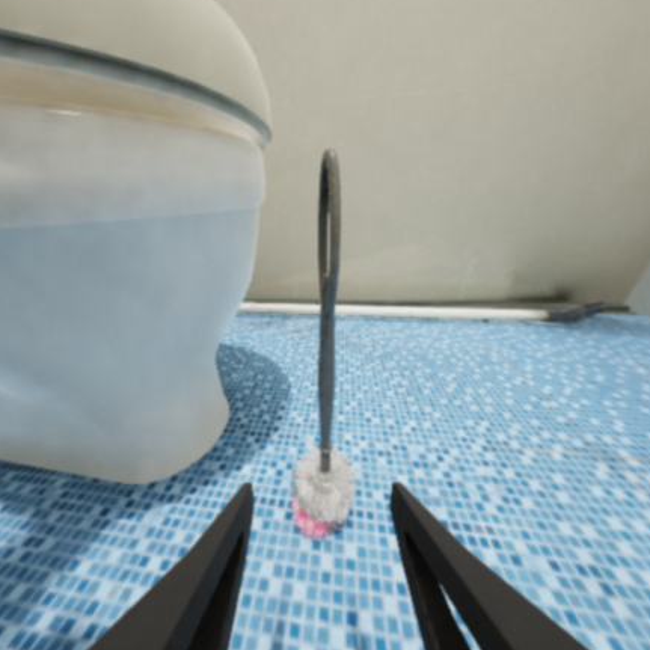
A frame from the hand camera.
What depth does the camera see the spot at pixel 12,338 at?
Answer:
around 15 centimeters
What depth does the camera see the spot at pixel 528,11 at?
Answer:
around 63 centimeters
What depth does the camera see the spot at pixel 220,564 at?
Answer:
around 6 centimeters
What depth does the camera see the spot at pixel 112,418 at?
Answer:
around 24 centimeters
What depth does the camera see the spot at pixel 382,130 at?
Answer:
around 73 centimeters
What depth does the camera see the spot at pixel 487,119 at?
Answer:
around 71 centimeters
